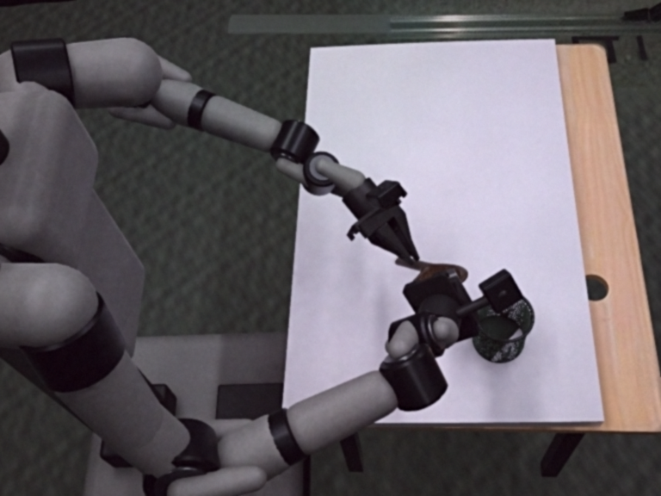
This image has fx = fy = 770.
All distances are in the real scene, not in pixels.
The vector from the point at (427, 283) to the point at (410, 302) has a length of 4.0 cm.
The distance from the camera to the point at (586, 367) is 121.6 cm.
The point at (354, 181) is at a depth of 116.8 cm.
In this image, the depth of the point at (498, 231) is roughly 135.7 cm.
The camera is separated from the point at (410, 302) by 102.9 cm.
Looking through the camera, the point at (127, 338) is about 109.7 cm away.
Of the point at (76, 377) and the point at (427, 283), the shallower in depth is the point at (76, 377).
